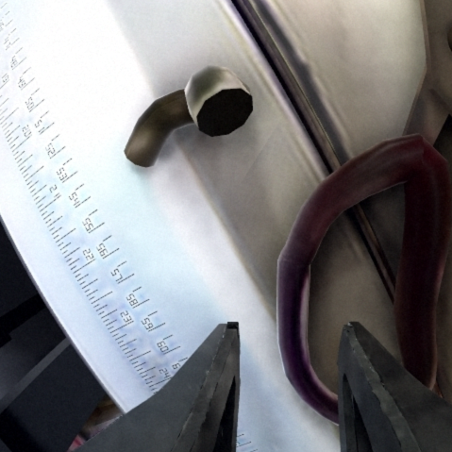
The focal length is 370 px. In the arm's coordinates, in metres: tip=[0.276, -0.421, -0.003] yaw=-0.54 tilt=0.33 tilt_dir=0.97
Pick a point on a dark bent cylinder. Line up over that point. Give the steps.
Dark bent cylinder: at (218, 94)
Where the gripper would land: (287, 319)
Offset right in the image ≈ -0.016 m
Offset up in the image ≈ 0.062 m
Image right, in the arm's axes = (cos(yaw), sin(yaw)) = (cos(-0.54), sin(-0.54)) = (0.858, -0.514)
Image up, in the arm's axes = (-sin(yaw), cos(yaw)) = (0.514, 0.858)
Move = offset right · image right + offset up · image up = -0.016 · (0.858, -0.514) + 0.062 · (0.514, 0.858) = (0.018, 0.061) m
Goal = tip + move = (0.276, -0.421) + (0.018, 0.061) = (0.294, -0.360) m
Distance to move = √(0.018² + 0.061²) = 0.064 m
Lined up before the move (within 0.02 m)? 0.064 ≥ 0.02, so no
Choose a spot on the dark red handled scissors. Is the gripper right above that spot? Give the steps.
Dark red handled scissors: at (448, 9)
Where the gripper would land: (287, 319)
Offset right in the image ≈ 0.051 m
Offset up in the image ≈ 0.098 m
Image right, in the arm's axes = (cos(yaw), sin(yaw)) = (cos(-0.54), sin(-0.54)) = (0.858, -0.514)
Image up, in the arm's axes = (-sin(yaw), cos(yaw)) = (0.514, 0.858)
Move = offset right · image right + offset up · image up = 0.051 · (0.858, -0.514) + 0.098 · (0.514, 0.858) = (0.094, 0.058) m
Goal = tip + move = (0.276, -0.421) + (0.094, 0.058) = (0.370, -0.363) m
Distance to move = √(0.094² + 0.058²) = 0.110 m
Lined up (within 0.02 m)? 0.110 ≥ 0.02, so no
